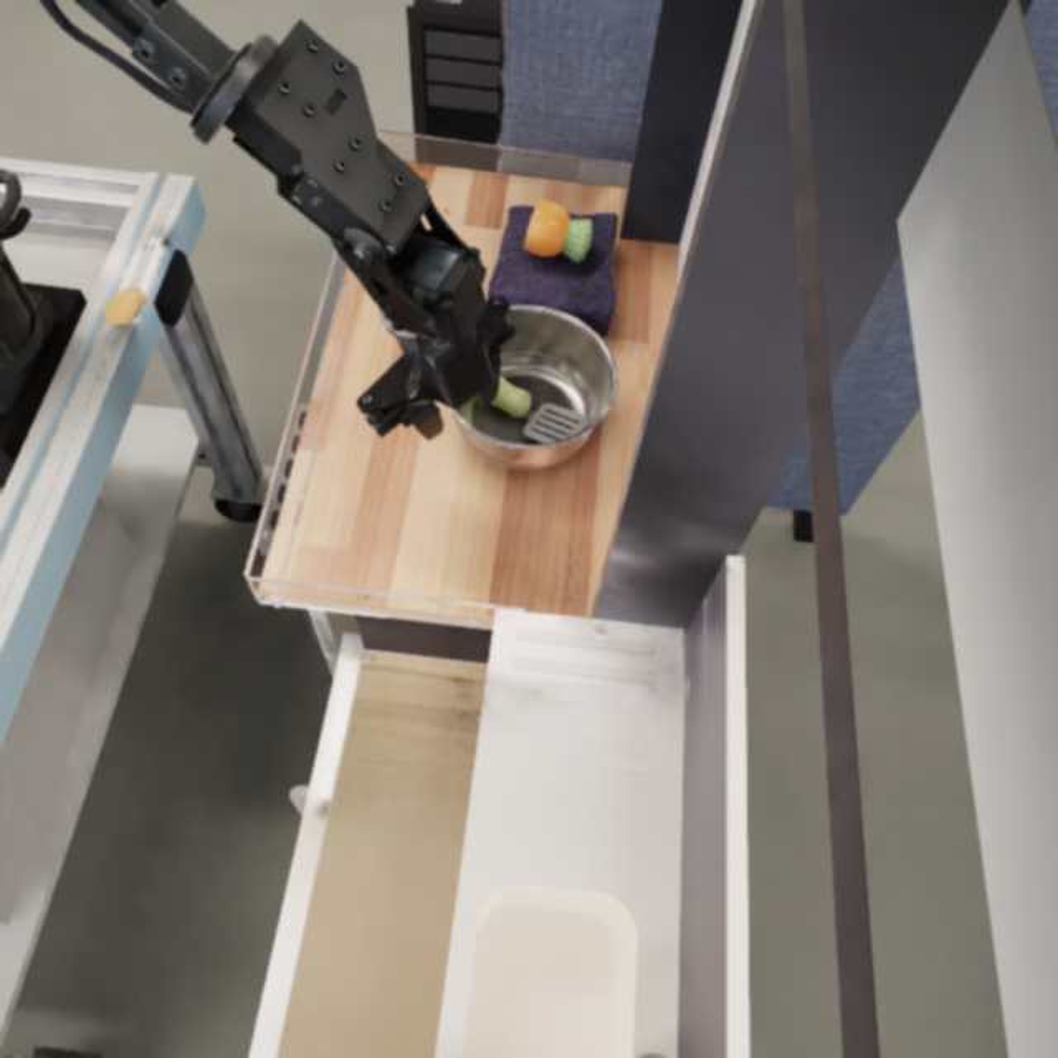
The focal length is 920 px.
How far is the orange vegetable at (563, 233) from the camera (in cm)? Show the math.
Physical span ≈ 4.5 cm
Edge pixels: (529, 224), (589, 241)
Span in pixels = sqrt((589 - 529)^2 + (241 - 224)^2) = 62 px
Distance = focal length * physical span / span in pixels = 920 * 4.5 / 62 = 66.8 cm
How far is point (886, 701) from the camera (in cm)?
109.9
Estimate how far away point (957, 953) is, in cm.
96.6
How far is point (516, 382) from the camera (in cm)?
64.4
